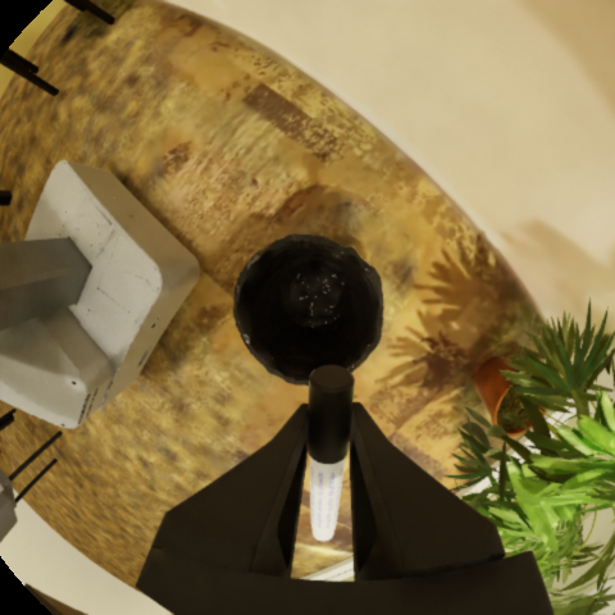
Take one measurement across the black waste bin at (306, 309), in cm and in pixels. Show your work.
Real size ≈ 27.3 cm
Edge pixels: (255, 253), (363, 361)
Size in pixels = √((363 − 255)² + (361 − 253)²) = 153 px
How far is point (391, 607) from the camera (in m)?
0.026
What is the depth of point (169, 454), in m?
0.865
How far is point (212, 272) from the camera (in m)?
0.726
